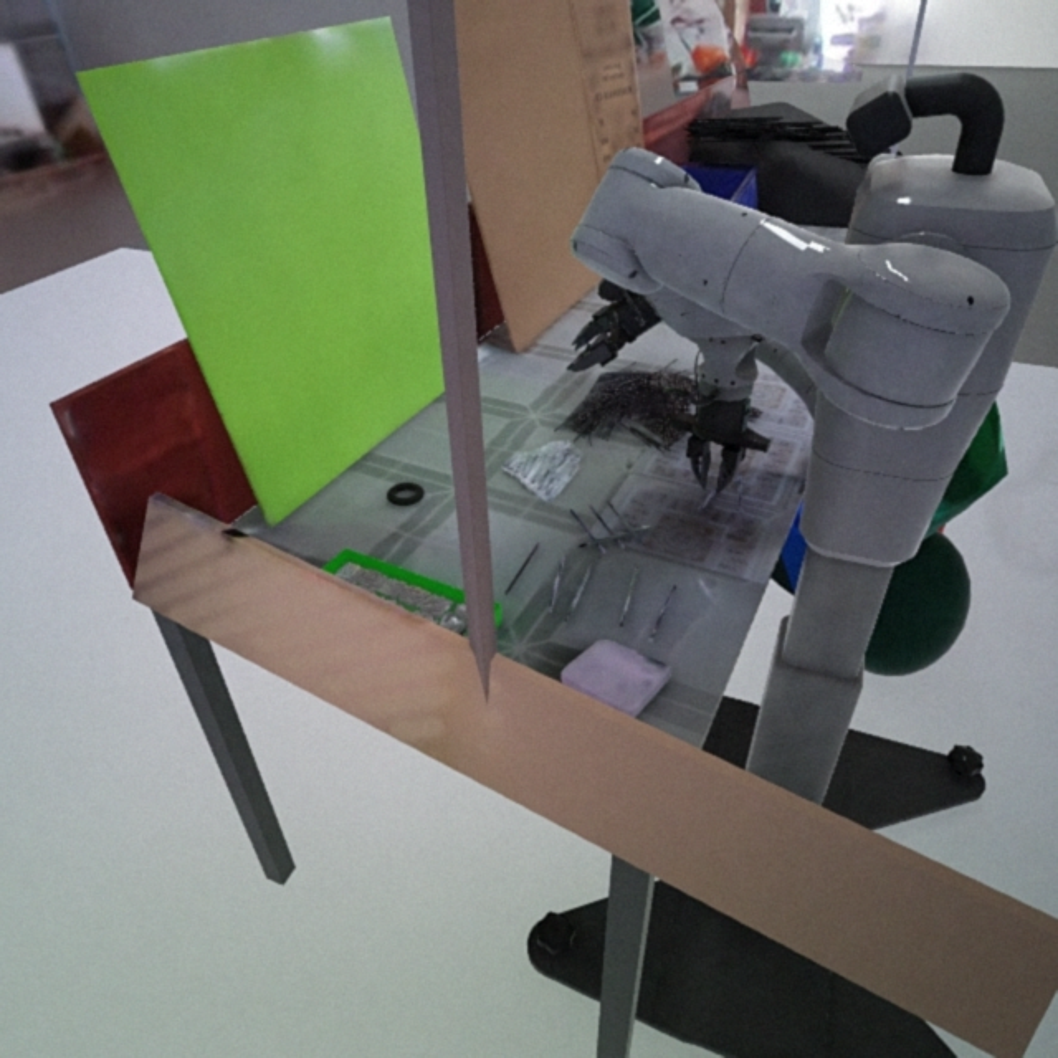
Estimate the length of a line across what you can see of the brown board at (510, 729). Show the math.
Real size ≈ 101.3 cm
Edge pixels: (140, 545), (1051, 1000)
Apparent size = √((1051 - 140)² + (1000 - 545)²) = 1018 px
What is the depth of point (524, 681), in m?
0.725
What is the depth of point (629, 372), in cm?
151.6
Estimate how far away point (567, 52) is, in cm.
185.7
